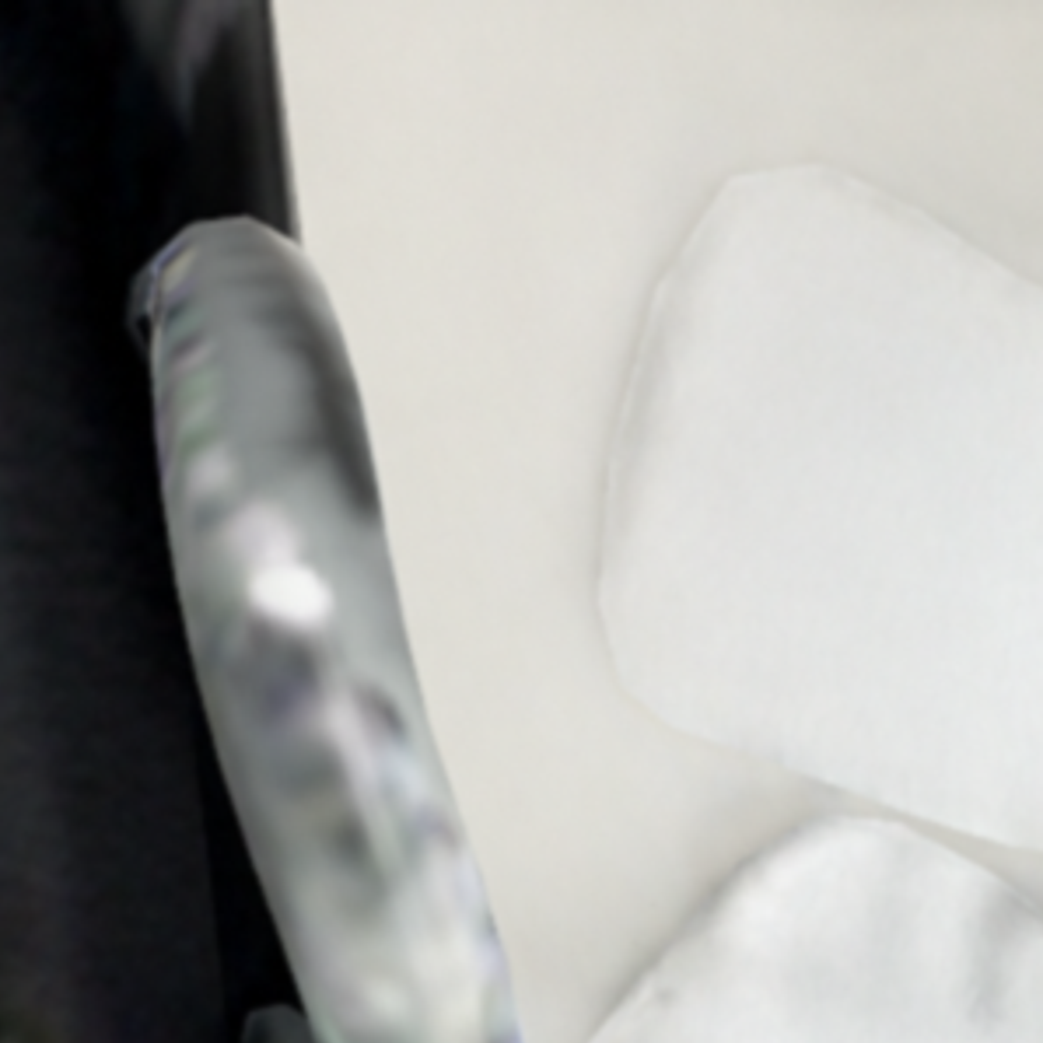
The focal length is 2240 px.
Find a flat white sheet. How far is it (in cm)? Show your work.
Pixel: (908, 537)
Edges: (837, 786), (1022, 280)
Size in the image = √((1022 - 837)² + (786 - 280)²) = 539 px
Real size ≈ 9.8 cm
Depth = focal length · real size / size in the image = 2240 · 9.8 / 539 = 40.7 cm
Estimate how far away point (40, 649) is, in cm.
25.5
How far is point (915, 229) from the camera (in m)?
0.399
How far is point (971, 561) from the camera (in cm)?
41.7
